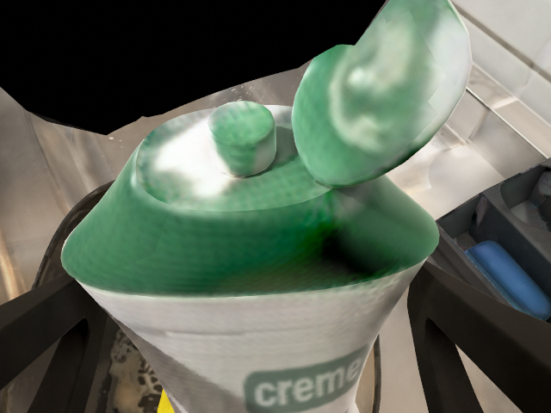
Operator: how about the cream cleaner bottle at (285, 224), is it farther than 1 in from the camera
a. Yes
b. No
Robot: a
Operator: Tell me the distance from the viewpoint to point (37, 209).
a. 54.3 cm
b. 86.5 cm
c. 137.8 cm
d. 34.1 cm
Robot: a
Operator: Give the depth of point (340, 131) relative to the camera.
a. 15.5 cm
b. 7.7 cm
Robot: b
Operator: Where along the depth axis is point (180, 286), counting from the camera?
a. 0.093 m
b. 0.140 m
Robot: a
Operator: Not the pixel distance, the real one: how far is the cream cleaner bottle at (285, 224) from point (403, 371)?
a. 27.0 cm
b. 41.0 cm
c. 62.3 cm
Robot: b
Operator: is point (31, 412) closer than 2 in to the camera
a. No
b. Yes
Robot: a
